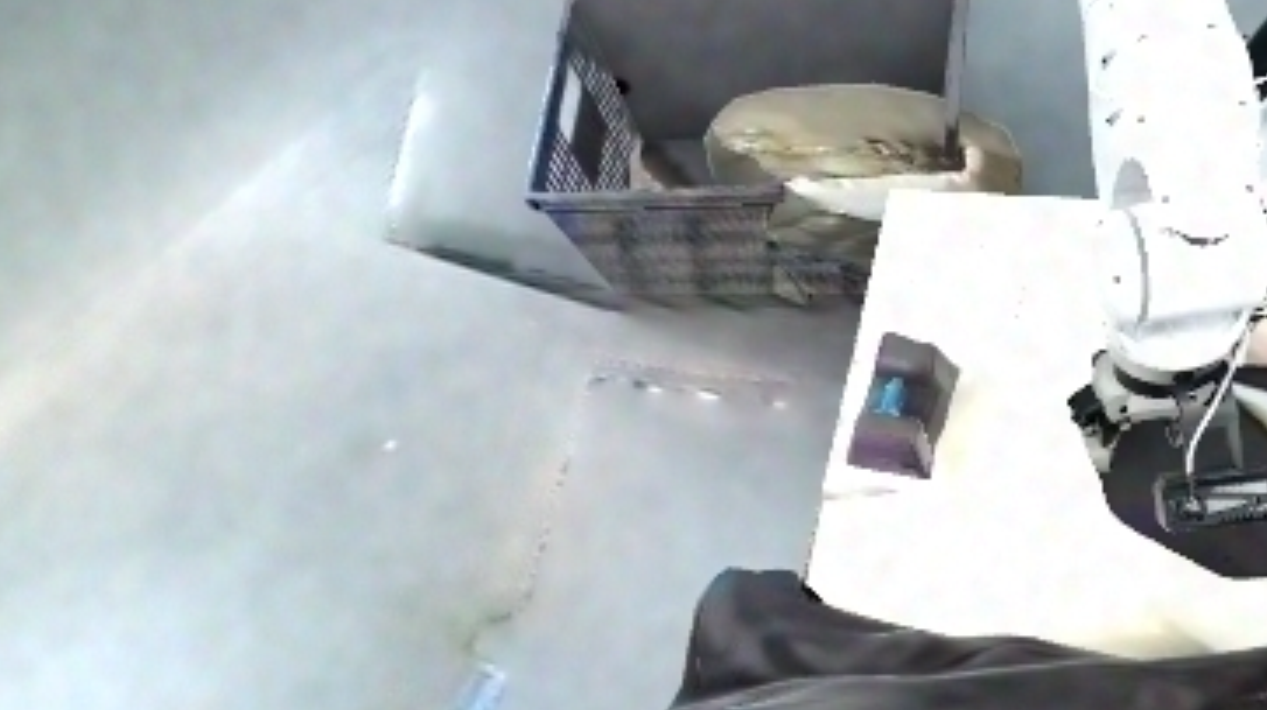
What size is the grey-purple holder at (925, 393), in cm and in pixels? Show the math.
Actual size ~ 12.3 cm
Edge pixels: (886, 472), (923, 343)
Size in pixels = sqrt((923 - 886)**2 + (472 - 343)**2) = 134 px
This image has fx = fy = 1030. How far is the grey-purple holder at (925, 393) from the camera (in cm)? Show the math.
Depth = focal length * actual size / size in pixels = 1030 * 12.3 / 134 = 94.5 cm
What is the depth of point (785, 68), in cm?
181.3
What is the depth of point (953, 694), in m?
0.736
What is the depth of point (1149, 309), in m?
0.629
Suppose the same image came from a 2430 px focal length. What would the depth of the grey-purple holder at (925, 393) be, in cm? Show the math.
Depth = focal length * actual size / size in pixels = 2430 * 12.3 / 134 = 223.1 cm
